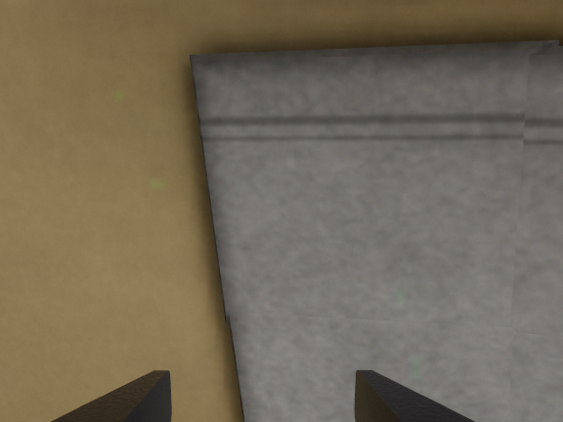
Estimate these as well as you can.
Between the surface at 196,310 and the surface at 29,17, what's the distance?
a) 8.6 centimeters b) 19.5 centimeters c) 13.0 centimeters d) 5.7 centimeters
a
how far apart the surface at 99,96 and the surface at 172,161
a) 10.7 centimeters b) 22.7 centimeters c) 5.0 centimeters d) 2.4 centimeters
d
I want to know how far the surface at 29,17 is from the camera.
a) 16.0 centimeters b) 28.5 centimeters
a
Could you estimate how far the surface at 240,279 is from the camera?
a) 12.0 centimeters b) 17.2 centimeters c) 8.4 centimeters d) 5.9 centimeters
b
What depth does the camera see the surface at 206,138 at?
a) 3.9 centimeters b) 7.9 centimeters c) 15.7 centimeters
c
